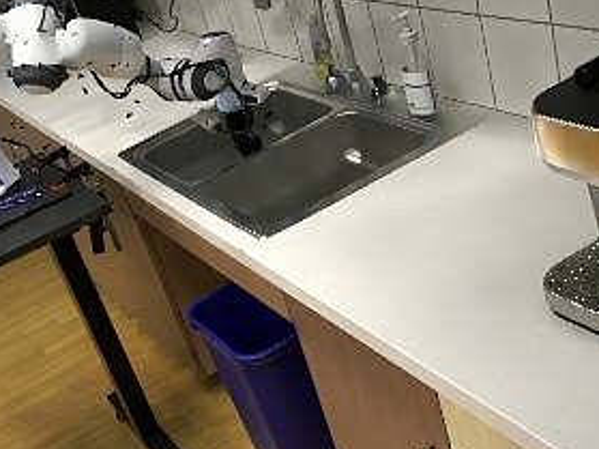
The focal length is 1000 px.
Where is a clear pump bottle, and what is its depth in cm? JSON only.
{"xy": [415, 63], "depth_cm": 208.2}
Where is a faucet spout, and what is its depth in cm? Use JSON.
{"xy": [346, 39], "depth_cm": 229.7}
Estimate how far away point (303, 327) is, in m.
1.94
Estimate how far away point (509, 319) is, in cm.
146.4
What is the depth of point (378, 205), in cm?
189.4
